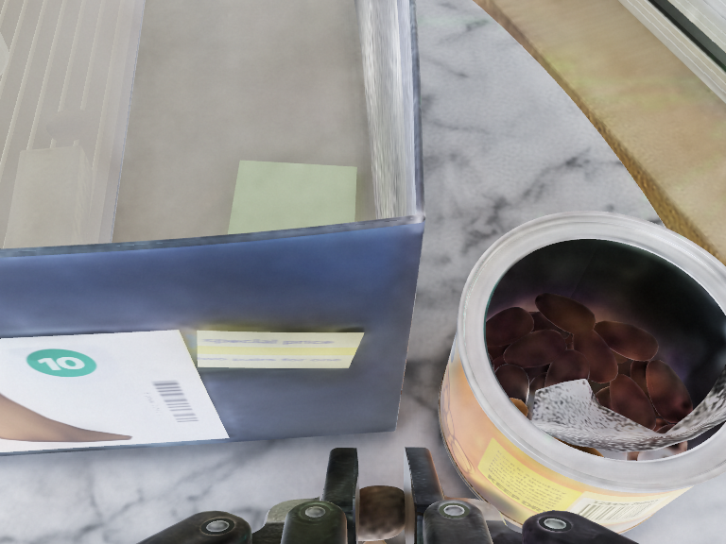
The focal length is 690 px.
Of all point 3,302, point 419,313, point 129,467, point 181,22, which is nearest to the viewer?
point 3,302

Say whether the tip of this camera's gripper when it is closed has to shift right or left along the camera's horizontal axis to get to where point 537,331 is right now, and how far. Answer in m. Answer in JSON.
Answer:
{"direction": "right", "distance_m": 0.056}

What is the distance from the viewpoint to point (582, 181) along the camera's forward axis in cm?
30.0

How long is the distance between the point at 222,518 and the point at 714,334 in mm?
158

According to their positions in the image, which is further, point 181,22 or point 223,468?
point 181,22

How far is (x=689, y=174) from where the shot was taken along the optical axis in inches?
13.41

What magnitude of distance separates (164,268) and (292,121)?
0.606 feet

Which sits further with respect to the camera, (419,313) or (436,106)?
(436,106)

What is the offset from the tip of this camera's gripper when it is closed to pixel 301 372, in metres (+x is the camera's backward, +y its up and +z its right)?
(-0.007, 0.028, -0.021)

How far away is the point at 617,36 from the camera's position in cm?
39.6

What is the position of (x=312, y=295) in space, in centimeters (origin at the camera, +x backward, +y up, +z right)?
(-15.6, -0.5, -1.1)

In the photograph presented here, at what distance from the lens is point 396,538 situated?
0.716ft

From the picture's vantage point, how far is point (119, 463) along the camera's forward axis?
0.754 ft

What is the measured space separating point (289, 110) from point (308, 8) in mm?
75

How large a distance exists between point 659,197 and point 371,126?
0.15 m

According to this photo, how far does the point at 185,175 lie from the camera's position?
295mm

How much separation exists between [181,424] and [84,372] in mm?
44

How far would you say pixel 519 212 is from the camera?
29.0cm

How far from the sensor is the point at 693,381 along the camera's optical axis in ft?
0.75

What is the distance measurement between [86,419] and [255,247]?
101 mm

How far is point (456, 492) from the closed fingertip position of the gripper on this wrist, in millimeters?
54

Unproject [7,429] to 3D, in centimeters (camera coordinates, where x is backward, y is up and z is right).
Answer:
(-20.6, -4.7, -10.6)

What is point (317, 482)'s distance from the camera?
0.23m

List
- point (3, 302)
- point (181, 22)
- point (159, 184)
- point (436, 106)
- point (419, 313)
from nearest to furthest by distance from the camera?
1. point (3, 302)
2. point (419, 313)
3. point (159, 184)
4. point (436, 106)
5. point (181, 22)

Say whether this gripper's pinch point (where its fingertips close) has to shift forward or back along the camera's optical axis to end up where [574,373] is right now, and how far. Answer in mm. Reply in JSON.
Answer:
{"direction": "forward", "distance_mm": 46}

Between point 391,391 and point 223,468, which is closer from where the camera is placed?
point 391,391

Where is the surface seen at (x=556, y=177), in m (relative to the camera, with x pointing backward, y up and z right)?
(-0.301, 0.041, 0.084)
